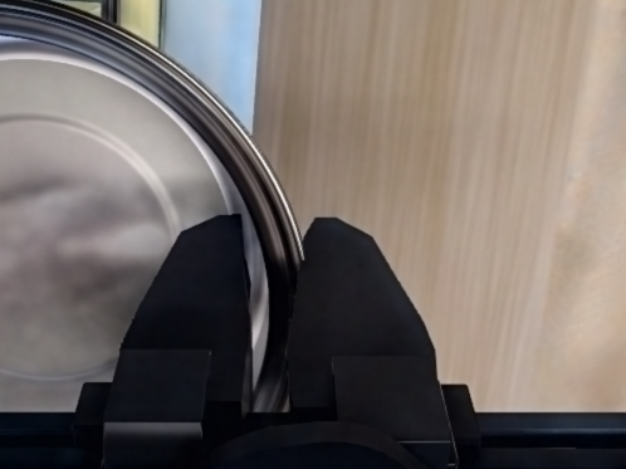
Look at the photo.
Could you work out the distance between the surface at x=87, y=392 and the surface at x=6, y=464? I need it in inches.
0.5 inches.

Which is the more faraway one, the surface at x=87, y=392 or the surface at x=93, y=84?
The surface at x=93, y=84.

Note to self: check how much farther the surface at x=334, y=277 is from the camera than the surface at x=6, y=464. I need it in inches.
0.9 inches.

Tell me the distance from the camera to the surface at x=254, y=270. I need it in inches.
6.6 inches.

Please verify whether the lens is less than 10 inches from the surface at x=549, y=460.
Yes.

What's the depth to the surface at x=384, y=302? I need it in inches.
5.0 inches.

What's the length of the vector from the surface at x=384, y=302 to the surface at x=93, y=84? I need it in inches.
2.7 inches.

